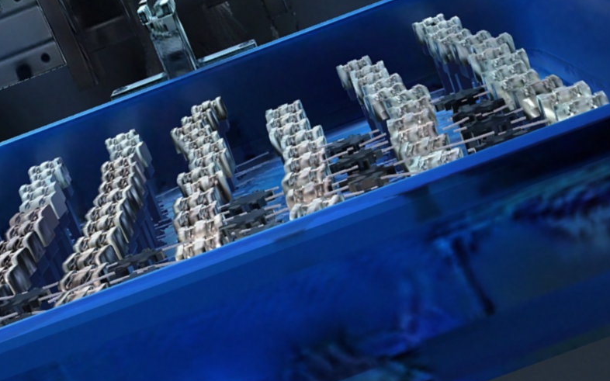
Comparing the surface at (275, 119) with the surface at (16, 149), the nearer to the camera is the surface at (275, 119).
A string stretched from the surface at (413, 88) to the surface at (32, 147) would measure 0.23 m.
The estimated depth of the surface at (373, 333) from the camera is 0.26 m.
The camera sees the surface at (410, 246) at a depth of 0.25 m.
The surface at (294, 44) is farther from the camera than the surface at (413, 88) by 0.11 m.
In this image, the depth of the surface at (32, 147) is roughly 0.51 m.
